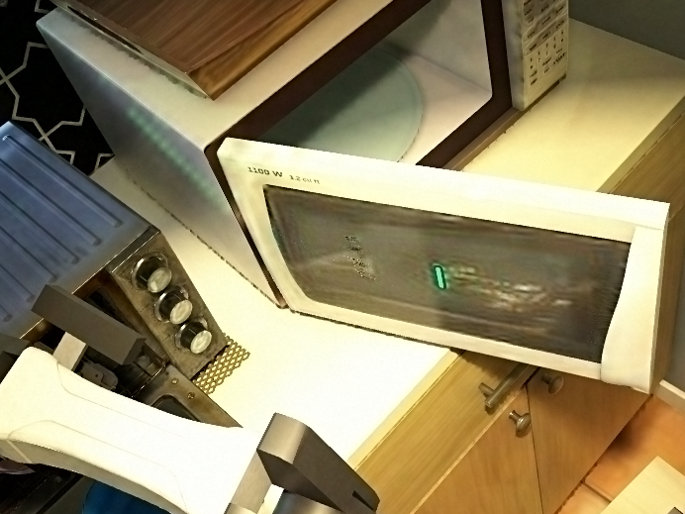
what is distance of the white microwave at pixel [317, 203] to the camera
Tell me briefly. 86.2 centimeters.
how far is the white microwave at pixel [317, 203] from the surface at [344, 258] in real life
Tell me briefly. ~8.4 centimeters
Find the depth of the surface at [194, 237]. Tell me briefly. I'd say 123.0 centimeters.
